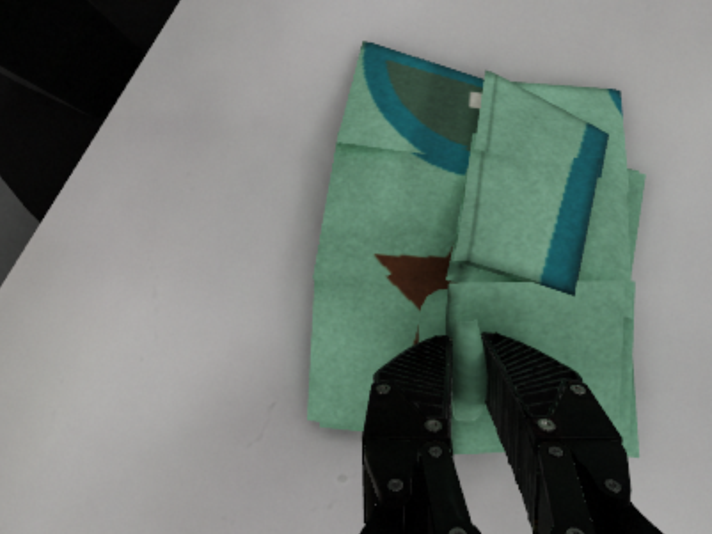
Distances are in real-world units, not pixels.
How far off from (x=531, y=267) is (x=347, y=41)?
17.8 cm

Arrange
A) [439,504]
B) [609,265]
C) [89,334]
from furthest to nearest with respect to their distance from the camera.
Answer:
[89,334], [609,265], [439,504]

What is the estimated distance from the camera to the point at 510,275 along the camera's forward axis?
17.6cm

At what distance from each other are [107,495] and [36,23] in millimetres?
635

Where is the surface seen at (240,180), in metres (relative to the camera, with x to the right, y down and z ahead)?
(-0.060, -0.053, 0.250)

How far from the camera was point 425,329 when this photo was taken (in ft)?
0.656

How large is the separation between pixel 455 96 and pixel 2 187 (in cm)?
122.6

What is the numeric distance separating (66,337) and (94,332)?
1.4 centimetres

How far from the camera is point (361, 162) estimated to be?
21.6cm

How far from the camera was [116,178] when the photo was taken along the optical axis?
10.16 inches

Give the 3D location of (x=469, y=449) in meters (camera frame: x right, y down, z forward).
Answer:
(0.057, 0.083, 0.193)

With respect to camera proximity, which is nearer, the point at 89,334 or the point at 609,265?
the point at 609,265

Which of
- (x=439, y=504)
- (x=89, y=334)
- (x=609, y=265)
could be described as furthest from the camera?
(x=89, y=334)

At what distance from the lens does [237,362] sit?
0.247 m

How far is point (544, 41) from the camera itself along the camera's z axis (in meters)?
0.230

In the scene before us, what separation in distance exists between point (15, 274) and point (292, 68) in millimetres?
189

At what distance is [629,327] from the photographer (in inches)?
7.03

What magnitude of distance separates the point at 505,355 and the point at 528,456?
0.153 ft

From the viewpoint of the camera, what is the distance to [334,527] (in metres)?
0.238

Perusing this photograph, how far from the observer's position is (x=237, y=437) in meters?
0.245

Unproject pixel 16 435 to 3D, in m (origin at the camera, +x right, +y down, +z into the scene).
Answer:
(-0.166, 0.083, 0.259)

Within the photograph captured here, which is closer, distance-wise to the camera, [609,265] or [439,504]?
[439,504]

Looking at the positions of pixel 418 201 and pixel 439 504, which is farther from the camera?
pixel 418 201
